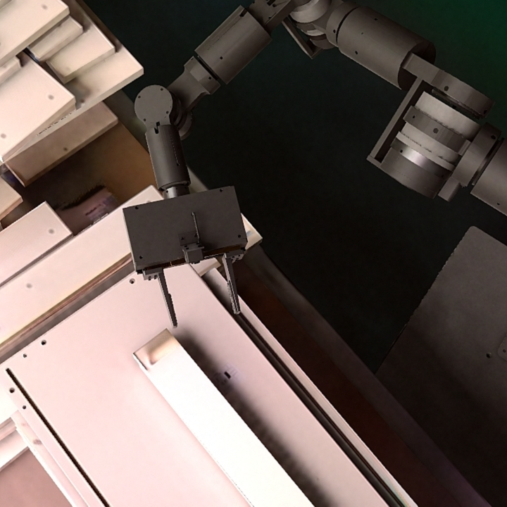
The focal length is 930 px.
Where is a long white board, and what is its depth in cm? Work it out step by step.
Pixel: (214, 422)
Edge pixels: (205, 445), (239, 416)
Span in the image = √((239 − 205)² + (445 − 416)²) = 45 px
True span ≈ 6.2 cm
Depth = focal length × true span ÷ span in the image = 930 × 6.2 ÷ 45 = 128.1 cm
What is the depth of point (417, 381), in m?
1.910
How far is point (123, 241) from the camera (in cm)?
154.0
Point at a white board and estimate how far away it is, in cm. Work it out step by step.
Pixel: (45, 296)
Edge pixels: (12, 278), (41, 319)
Span in the image = √((41 − 12)² + (319 − 278)²) = 50 px
True span ≈ 8.2 cm
Depth = focal length × true span ÷ span in the image = 930 × 8.2 ÷ 50 = 152.5 cm
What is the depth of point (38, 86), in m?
1.434
